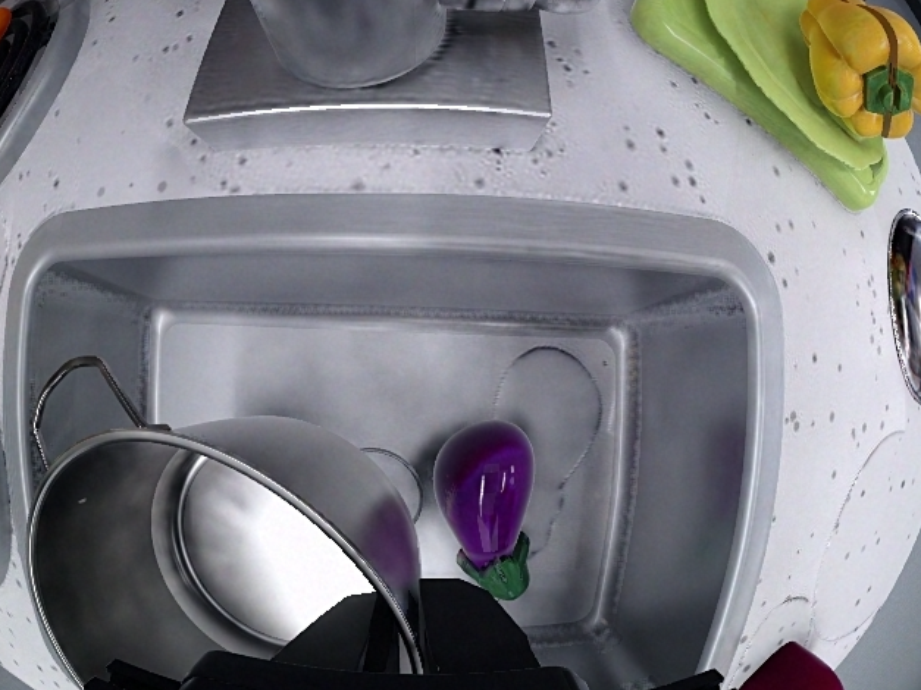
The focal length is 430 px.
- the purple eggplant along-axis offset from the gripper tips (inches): 2
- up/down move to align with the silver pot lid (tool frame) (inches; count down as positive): -3
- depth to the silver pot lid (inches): 4
